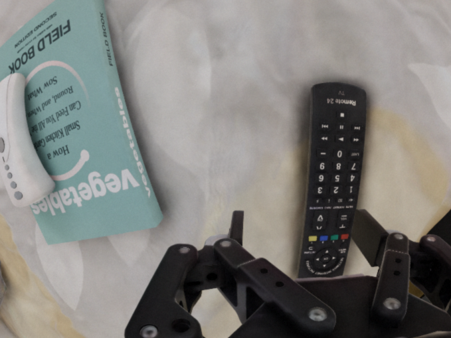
Teleop check — nudging the hand 0.021 meters forward, would it still be short of the teal book near (77, 135)? (yes/no)
=> yes
For this frame, decide whether the end effector is aligned with the black tv remote near (323, 259) to within 0.048 meters. (yes/no)
=> no
How far apart are the jaw tips and the white remote near (21, 188)? A rough figure will do.
=> 0.25 meters
